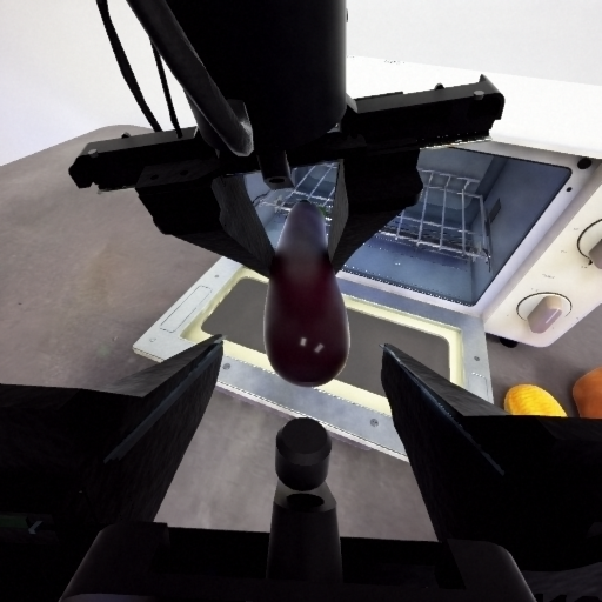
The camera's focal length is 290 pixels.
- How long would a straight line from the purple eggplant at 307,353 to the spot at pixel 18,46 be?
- 108.2 cm
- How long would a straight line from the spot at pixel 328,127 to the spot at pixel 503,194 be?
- 32.3 cm
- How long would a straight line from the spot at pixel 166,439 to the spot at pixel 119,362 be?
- 24.1 cm
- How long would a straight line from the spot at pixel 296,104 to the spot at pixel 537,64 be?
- 56.8 cm
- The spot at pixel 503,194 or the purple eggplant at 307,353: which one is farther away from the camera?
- The spot at pixel 503,194
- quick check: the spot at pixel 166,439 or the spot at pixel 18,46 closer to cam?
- The spot at pixel 166,439
